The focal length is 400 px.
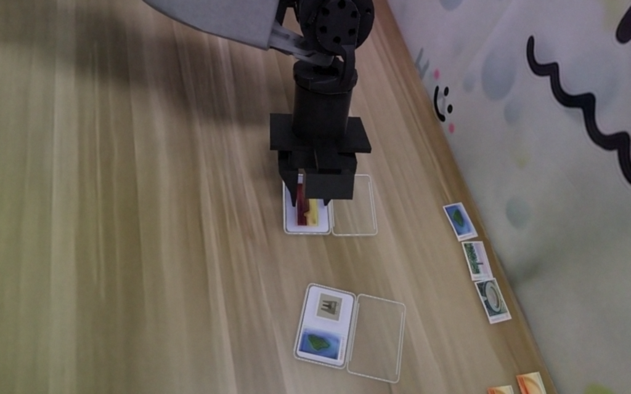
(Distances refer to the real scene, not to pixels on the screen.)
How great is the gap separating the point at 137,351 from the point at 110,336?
3.1 cm

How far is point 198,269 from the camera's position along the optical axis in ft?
1.45

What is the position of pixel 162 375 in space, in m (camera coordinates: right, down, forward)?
(-0.151, 0.177, 0.392)

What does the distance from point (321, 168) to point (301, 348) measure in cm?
20.1

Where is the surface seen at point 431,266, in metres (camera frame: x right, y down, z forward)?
(0.144, 0.087, 0.492)

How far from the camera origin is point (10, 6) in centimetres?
55.7

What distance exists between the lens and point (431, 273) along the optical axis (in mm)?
488

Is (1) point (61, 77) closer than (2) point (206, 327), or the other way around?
(2) point (206, 327)

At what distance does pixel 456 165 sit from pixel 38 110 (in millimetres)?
556

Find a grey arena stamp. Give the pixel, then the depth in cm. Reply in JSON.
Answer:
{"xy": [496, 300], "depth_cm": 48.6}

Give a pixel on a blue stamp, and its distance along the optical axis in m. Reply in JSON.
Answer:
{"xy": [332, 347], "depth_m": 0.424}

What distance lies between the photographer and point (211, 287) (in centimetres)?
43.7

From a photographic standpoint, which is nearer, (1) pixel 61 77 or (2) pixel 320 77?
(2) pixel 320 77

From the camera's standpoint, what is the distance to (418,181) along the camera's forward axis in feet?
1.79

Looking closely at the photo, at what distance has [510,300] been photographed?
1.608 ft

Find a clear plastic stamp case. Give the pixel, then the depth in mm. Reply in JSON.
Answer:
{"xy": [380, 353], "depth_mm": 433}

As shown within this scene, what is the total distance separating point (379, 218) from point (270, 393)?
23.8cm

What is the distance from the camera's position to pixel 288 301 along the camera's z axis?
44.4 centimetres

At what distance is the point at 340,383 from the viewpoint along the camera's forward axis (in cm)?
41.6

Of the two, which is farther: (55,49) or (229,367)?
(55,49)
